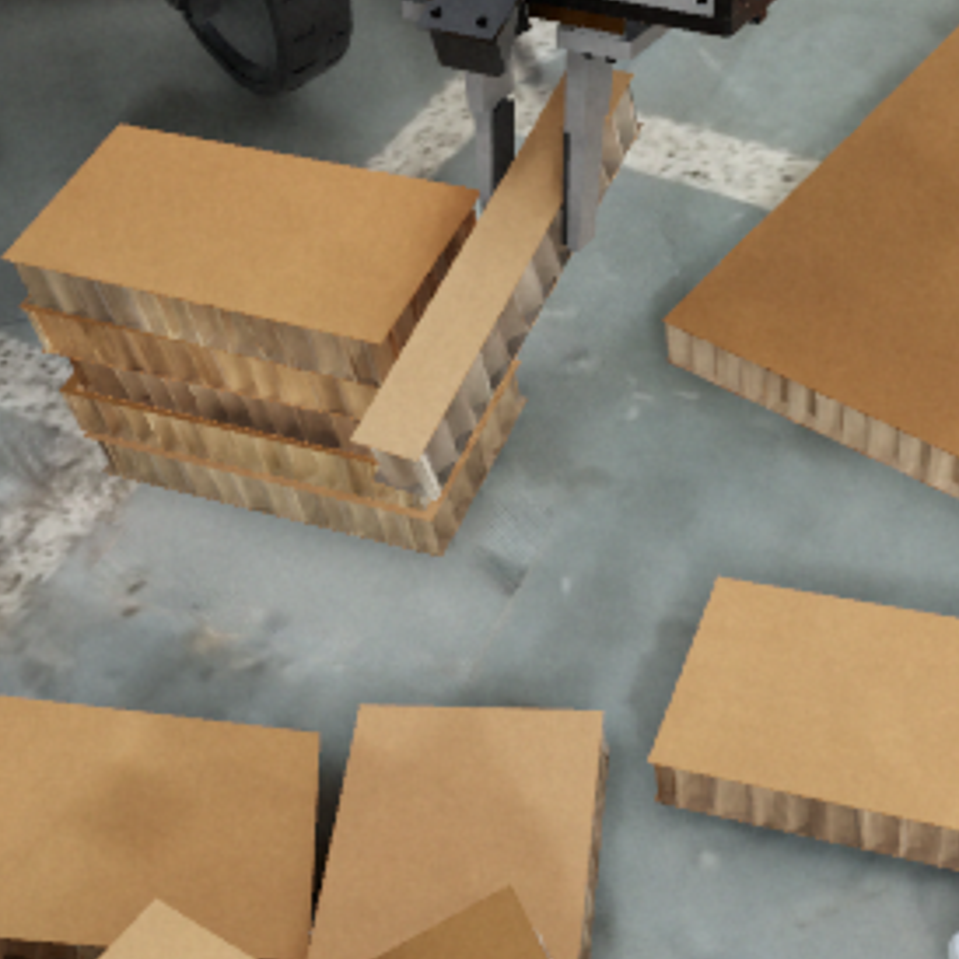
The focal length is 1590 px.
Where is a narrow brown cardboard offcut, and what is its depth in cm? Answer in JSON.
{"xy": [530, 201], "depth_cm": 55.9}
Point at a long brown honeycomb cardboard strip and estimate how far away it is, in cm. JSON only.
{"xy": [911, 337], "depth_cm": 70.1}
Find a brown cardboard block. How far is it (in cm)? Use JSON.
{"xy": [302, 250], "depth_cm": 63.2}
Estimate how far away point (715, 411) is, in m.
0.725
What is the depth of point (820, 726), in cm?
57.9
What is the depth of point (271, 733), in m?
0.611
